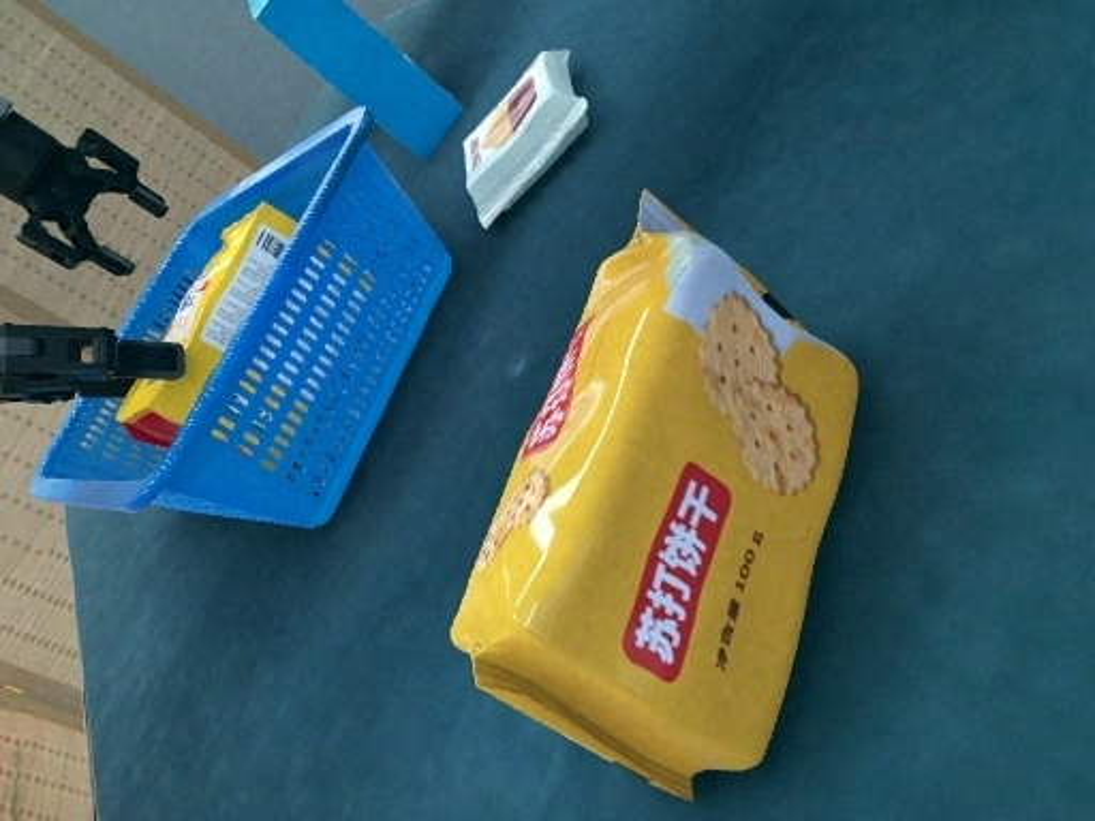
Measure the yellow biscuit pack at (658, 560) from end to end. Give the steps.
Real size ≈ 13.8 cm
Endpoints: (585, 748), (765, 288)
Size in the image = √((765 − 585)² + (748 − 288)²) = 494 px
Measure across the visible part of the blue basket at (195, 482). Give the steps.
Real size ≈ 23.2 cm
Endpoints: (174, 508), (376, 156)
Size in the image = √((376 − 174)² + (508 − 156)²) = 406 px
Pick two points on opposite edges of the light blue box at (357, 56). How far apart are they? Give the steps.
Real size ≈ 5.2 cm
Endpoints: (333, 85), (378, 32)
Size in the image = √((378 − 333)² + (85 − 32)²) = 70 px
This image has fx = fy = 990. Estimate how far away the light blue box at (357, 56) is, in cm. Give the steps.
Distance from the camera = focal length × real size / size in the image = 990 × 5.2 / 70 = 73.5 cm
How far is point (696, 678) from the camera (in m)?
0.251
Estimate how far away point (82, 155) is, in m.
0.980
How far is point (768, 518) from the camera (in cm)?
27.7
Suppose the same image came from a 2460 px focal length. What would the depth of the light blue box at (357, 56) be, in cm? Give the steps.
Distance from the camera = focal length × real size / size in the image = 2460 × 5.2 / 70 = 182.7 cm
